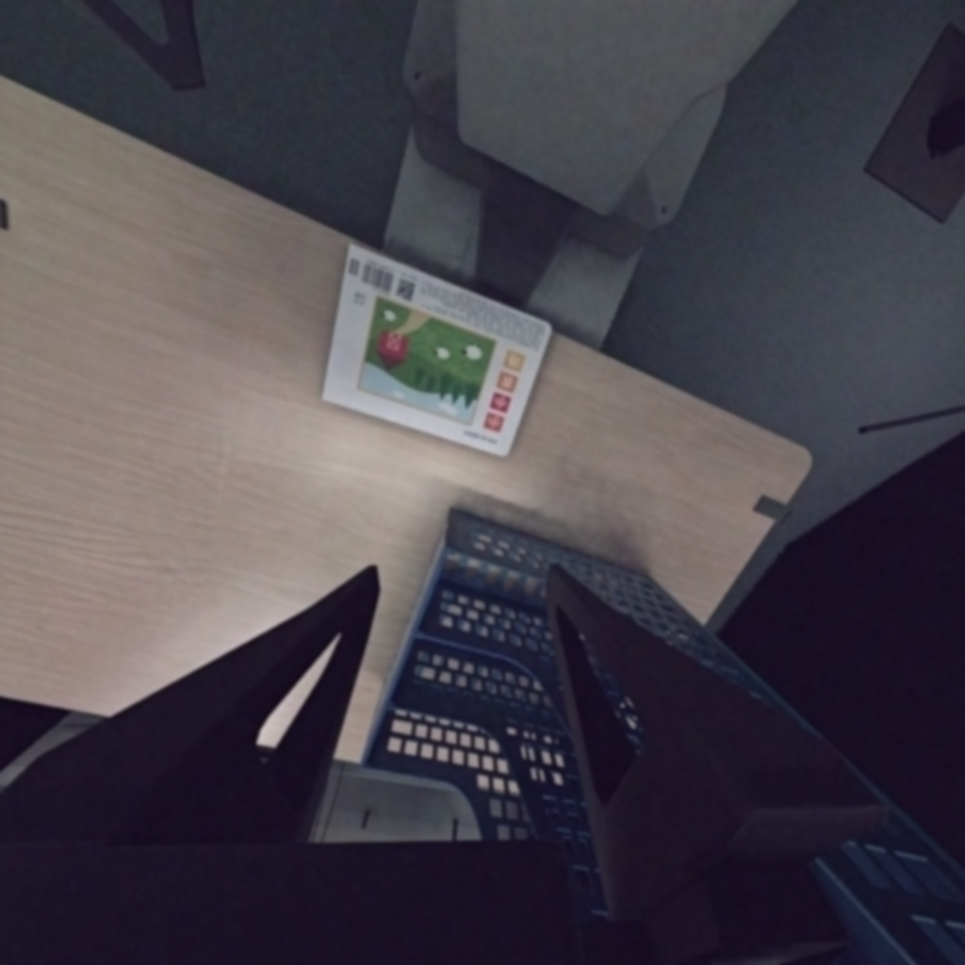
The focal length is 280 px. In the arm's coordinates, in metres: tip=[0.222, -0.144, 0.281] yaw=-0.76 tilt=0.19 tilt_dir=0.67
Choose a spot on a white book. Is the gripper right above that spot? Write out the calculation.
White book: at (464, 361)
Going straight down, the gripper lands at: (464, 470)
Gap right in the picture ≈ -0.004 m
Gap up in the picture ≈ 0.104 m
Picture right, in the arm's axes = (cos(yaw), sin(yaw)) = (cos(-0.76), sin(-0.76)) = (0.725, -0.689)
Picture up, in the arm's axes = (-sin(yaw), cos(yaw)) = (0.689, 0.725)
Move = gap right × picture right + gap up × picture up = -0.004 × (0.725, -0.689) + 0.104 × (0.689, 0.725) = (0.069, 0.078) m
Goal = tip + move = (0.222, -0.144) + (0.069, 0.078) = (0.291, -0.066) m
Length of the move = √(0.069² + 0.078²) = 0.104 m
Lined up (within 0.02 m)? 0.104 ≥ 0.02, so no
